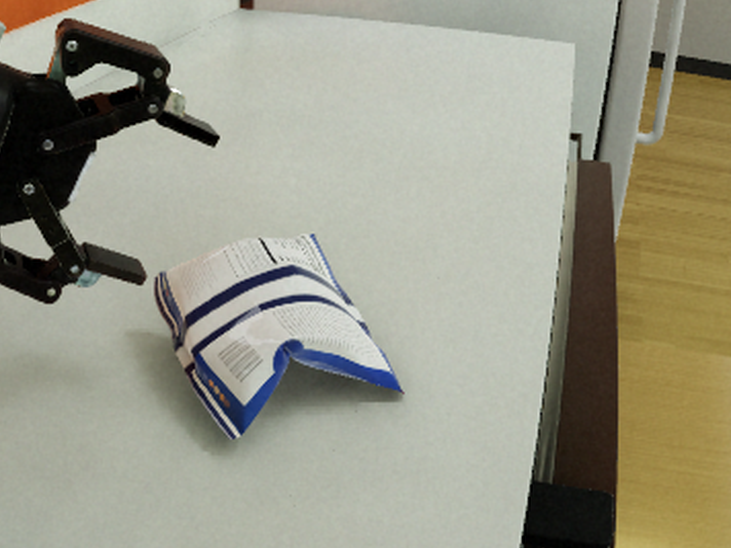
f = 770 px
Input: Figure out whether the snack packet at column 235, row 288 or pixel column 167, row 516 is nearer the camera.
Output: Pixel column 167, row 516.
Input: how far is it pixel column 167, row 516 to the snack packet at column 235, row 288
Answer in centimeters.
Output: About 13.9 centimeters.
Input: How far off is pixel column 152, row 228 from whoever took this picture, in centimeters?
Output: About 62.0 centimeters.
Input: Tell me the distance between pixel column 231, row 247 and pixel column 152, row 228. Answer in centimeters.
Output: About 18.7 centimeters.
